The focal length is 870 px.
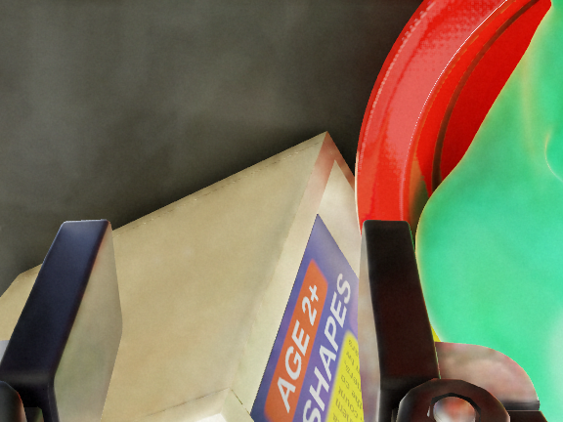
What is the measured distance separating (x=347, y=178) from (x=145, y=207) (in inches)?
3.10

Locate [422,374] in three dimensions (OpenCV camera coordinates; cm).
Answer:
(1.6, 1.9, 10.1)

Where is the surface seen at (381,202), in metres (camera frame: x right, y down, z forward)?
(0.028, -0.002, 0.240)

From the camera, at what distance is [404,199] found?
0.238 meters

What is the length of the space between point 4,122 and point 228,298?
0.463 feet

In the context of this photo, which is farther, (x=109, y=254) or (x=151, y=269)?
(x=151, y=269)

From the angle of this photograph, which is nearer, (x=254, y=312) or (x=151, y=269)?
(x=254, y=312)

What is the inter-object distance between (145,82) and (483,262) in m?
0.135

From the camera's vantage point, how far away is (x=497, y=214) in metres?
0.215

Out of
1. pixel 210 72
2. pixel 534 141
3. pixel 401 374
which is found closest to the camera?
pixel 401 374

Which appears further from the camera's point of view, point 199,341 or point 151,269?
point 151,269

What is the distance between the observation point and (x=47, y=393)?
10.1 cm

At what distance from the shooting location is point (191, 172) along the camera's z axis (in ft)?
1.006

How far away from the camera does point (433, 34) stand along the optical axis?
0.214m

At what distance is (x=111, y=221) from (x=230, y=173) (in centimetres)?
5.2

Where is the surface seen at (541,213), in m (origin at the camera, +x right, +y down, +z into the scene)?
(0.060, 0.001, 0.201)

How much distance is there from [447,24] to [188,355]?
10.1 centimetres

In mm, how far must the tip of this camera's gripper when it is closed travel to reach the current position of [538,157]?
87

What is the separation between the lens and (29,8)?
28.8cm

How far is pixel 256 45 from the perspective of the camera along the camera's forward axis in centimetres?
27.9

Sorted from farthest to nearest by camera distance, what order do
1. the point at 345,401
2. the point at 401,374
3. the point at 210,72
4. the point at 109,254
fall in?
1. the point at 210,72
2. the point at 345,401
3. the point at 109,254
4. the point at 401,374

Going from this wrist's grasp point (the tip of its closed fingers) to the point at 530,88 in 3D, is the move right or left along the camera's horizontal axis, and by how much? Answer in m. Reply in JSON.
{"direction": "right", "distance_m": 0.063}

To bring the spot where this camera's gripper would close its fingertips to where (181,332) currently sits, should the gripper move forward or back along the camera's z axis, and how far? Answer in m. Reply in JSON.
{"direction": "forward", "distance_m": 0.073}

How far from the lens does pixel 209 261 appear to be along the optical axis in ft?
0.795

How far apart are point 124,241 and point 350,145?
0.281ft

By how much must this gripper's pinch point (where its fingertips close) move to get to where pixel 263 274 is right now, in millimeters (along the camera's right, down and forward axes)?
(3, 7, 76)

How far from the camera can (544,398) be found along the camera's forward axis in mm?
210
